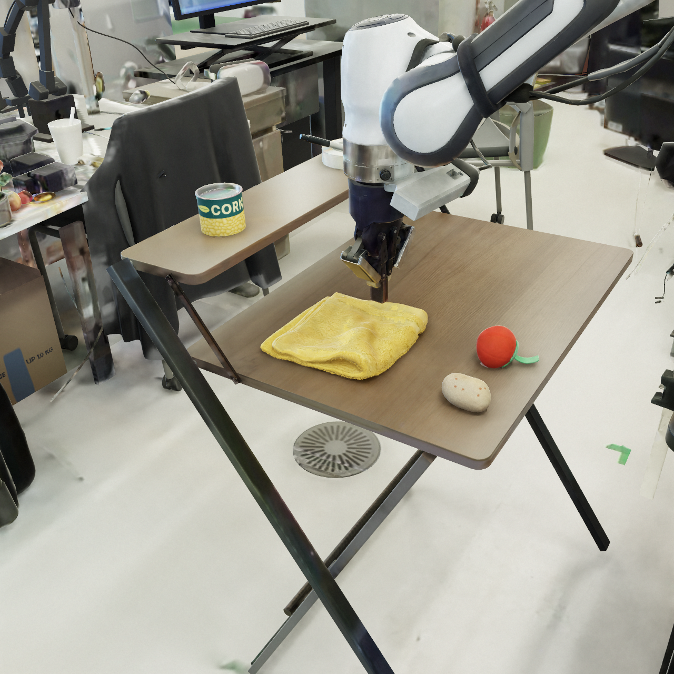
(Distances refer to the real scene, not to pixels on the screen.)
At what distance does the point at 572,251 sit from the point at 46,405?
5.126 ft

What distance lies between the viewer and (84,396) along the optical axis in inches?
86.09

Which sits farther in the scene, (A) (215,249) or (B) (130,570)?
(B) (130,570)

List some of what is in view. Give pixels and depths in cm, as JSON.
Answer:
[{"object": "red tomato", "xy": [501, 343], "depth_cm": 94.1}, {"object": "beige potato", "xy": [453, 386], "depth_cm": 88.6}, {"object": "yellow towel", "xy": [358, 352], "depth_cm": 94.0}]

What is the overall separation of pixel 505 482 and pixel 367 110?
47.44 inches

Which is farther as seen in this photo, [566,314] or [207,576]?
[207,576]

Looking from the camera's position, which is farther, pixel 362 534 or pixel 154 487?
pixel 154 487

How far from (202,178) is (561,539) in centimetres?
129.0

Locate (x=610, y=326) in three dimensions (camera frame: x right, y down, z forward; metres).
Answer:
(0.894, -0.035, 2.442)

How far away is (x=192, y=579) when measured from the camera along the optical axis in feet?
5.198

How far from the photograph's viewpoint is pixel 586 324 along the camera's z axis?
107.4 cm

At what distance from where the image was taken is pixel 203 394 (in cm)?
100.6

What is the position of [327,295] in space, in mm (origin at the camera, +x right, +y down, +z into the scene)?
(-14, -64, 1155)

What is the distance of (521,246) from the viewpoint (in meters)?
1.287

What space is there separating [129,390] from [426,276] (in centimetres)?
128.4

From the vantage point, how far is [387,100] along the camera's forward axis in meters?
0.757

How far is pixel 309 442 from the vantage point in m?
1.971

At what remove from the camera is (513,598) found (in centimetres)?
151.6
